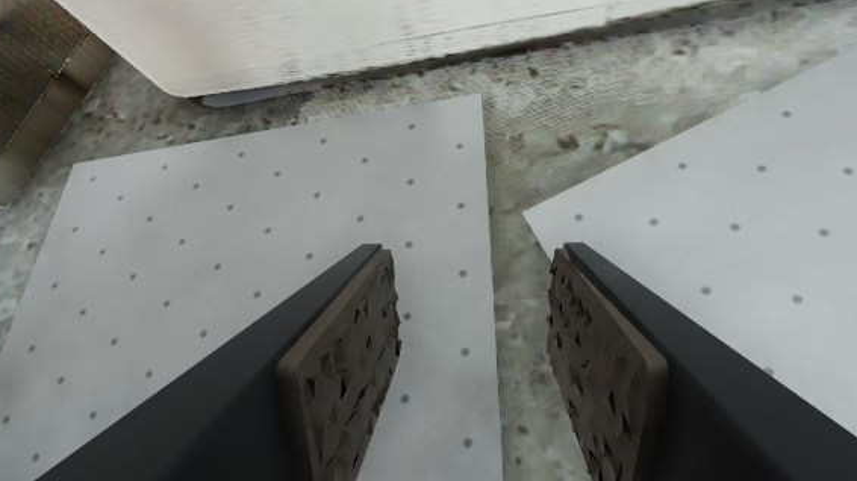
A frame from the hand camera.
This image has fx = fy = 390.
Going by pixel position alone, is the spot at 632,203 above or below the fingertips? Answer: Above
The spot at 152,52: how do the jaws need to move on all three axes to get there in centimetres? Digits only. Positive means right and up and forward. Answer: (-10.6, 6.1, 7.1)
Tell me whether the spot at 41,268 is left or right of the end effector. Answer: left
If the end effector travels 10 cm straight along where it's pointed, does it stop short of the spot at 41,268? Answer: No
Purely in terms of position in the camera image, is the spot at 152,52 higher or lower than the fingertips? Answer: Higher
